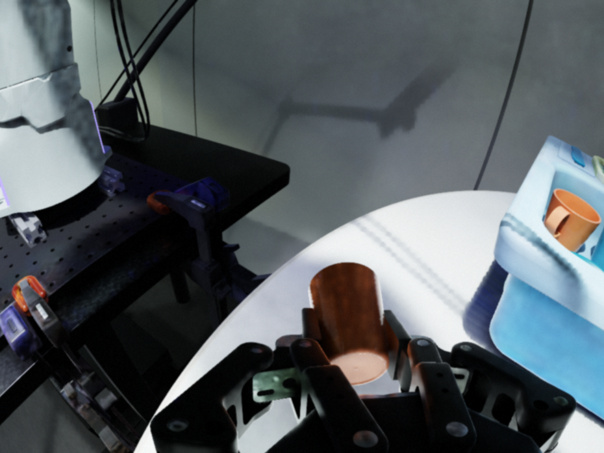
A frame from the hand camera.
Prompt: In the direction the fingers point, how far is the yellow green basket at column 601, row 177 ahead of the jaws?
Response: Approx. 8.9 cm

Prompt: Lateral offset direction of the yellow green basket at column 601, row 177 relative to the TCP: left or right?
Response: Right

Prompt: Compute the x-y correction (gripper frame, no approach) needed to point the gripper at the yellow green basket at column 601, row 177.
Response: Right 30.5 cm, up 9.7 cm

